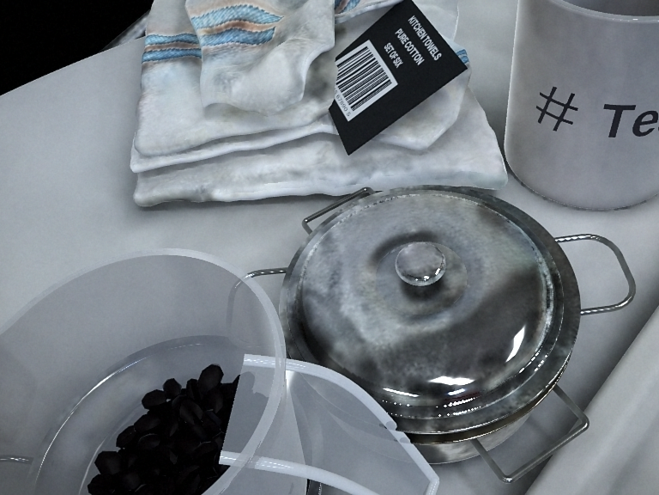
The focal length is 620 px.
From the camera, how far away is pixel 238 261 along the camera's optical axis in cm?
28.7

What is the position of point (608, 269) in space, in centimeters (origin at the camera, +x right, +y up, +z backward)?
(11.8, -0.9, -25.5)

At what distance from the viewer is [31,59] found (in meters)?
0.59

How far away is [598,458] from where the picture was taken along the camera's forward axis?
0.18 metres

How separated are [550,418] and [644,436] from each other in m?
0.03

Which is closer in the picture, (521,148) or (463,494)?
(463,494)

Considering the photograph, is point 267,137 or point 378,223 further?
point 267,137

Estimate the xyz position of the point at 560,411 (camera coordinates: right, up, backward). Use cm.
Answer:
(8.4, -5.9, -21.9)

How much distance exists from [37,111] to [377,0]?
22.0 centimetres

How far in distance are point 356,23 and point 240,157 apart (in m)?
0.09

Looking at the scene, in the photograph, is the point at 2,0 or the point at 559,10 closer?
the point at 559,10

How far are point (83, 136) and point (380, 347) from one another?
0.833 ft

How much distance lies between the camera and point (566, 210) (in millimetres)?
278

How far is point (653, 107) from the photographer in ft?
0.75

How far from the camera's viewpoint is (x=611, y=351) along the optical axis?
231mm

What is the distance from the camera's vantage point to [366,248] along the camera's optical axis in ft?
0.70

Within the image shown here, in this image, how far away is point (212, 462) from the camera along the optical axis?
0.664 feet
